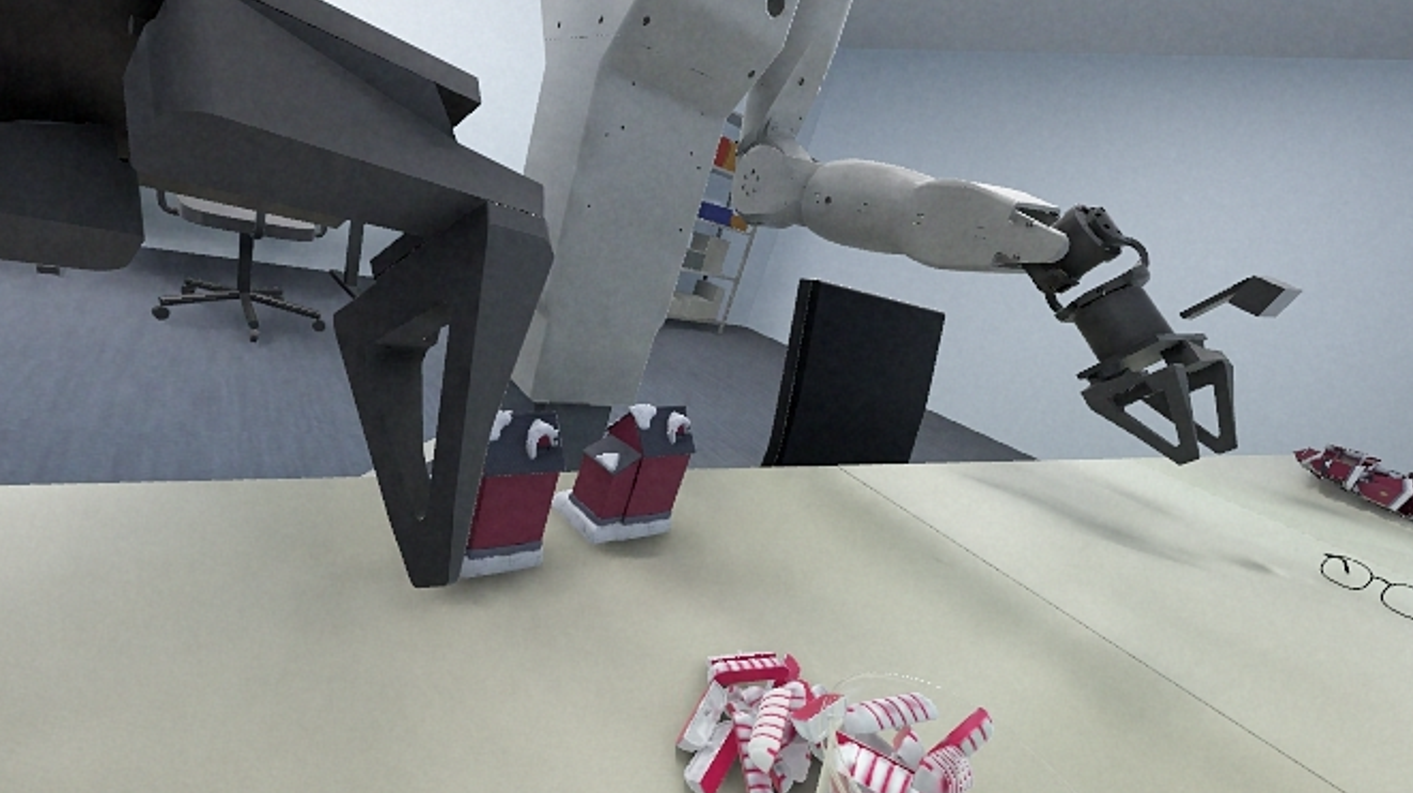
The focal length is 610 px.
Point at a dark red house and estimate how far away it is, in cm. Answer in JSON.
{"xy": [608, 484], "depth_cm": 47.7}
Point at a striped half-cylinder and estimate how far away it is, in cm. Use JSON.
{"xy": [768, 749], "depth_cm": 30.6}
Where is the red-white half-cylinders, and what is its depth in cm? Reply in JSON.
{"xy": [693, 727], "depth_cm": 33.2}
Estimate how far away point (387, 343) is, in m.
0.151
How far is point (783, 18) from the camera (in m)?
0.652
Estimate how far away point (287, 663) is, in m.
0.311
